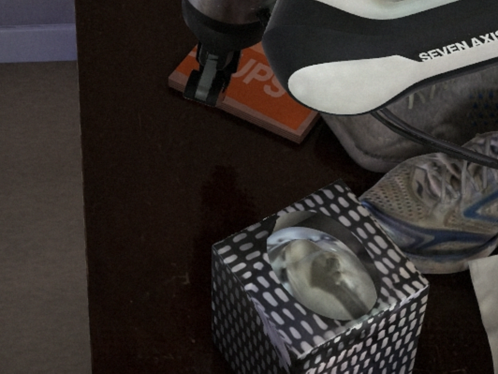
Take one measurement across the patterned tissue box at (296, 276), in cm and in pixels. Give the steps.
True size ≈ 15.7 cm
Edges: (211, 276), (424, 276)
Size in pixels = 424 − 211 = 213 px
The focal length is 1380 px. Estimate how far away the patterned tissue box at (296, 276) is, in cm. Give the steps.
Depth = focal length × true size ÷ size in pixels = 1380 × 15.7 ÷ 213 = 101.7 cm
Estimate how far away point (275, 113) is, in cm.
123.9
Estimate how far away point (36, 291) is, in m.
2.050
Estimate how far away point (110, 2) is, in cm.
133.3
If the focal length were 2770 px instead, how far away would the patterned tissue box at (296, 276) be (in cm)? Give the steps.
Depth = focal length × true size ÷ size in pixels = 2770 × 15.7 ÷ 213 = 204.2 cm
